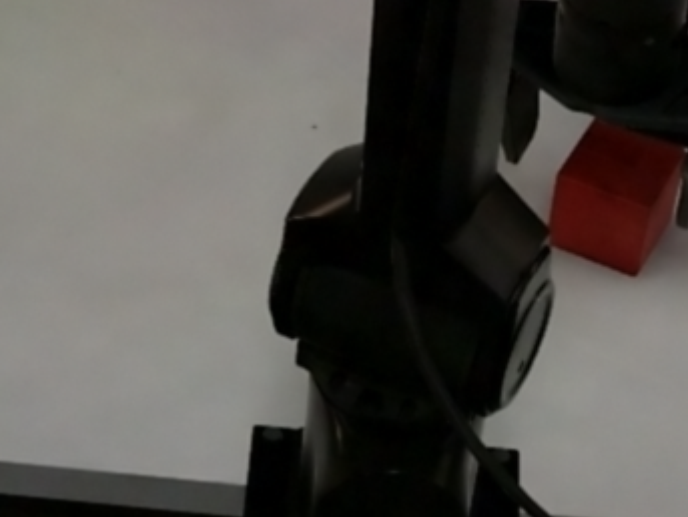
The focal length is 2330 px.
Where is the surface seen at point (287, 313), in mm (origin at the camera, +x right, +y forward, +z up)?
(-22, 906, -21)

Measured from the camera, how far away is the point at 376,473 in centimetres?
87.7

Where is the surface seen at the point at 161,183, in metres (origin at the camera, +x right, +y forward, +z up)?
(-0.094, 1.200, 0.039)

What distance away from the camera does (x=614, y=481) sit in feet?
3.532

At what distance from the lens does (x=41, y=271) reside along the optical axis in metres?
1.152

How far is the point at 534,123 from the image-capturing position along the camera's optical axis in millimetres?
1153

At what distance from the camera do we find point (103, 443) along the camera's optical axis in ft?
3.534

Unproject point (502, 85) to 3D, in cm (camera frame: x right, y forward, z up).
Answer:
(5.5, 81.3, 6.0)

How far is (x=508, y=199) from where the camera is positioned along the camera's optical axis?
850 millimetres

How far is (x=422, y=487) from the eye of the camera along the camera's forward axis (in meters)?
0.882

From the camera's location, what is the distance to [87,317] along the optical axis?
1.132 m

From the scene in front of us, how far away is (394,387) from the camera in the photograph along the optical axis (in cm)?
88.8
